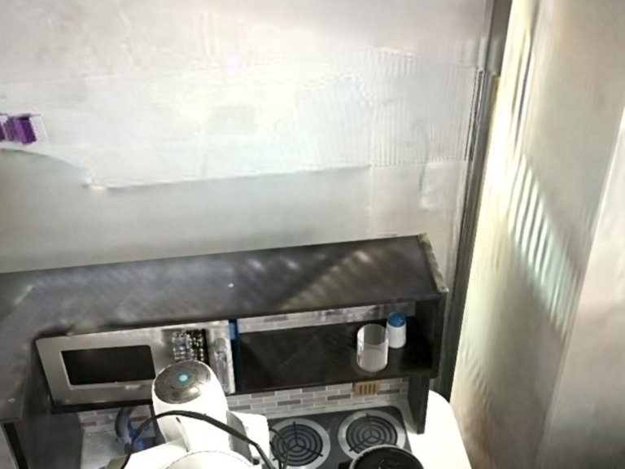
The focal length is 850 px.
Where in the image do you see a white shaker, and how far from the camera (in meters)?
[394, 338], 1.351 meters

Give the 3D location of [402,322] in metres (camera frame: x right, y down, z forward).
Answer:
(0.142, 0.138, 1.336)

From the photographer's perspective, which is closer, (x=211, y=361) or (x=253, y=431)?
(x=253, y=431)

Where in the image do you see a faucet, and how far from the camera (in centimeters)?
[123, 434], 133.9 centimeters

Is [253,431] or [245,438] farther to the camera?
[253,431]

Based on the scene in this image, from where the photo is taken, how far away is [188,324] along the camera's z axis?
1208 mm

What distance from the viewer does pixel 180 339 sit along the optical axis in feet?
3.994

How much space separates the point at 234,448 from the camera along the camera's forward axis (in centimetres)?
98.2

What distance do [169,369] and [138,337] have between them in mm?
200

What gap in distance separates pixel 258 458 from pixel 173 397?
0.179 metres

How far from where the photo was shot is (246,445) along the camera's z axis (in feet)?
3.274

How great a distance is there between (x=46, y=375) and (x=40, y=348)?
5.7 centimetres

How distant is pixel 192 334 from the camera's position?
1213mm

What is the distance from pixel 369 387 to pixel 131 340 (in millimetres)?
483

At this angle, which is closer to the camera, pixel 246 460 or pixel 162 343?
pixel 246 460

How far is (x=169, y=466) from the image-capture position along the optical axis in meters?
0.748

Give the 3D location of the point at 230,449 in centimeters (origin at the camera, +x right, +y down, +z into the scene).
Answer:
(-9.4, 24.8, 97.8)

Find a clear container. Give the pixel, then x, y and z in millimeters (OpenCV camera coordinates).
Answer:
(369, 348), at (88, 175, 1295)

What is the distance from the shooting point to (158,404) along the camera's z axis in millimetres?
997

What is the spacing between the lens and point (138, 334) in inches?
47.42
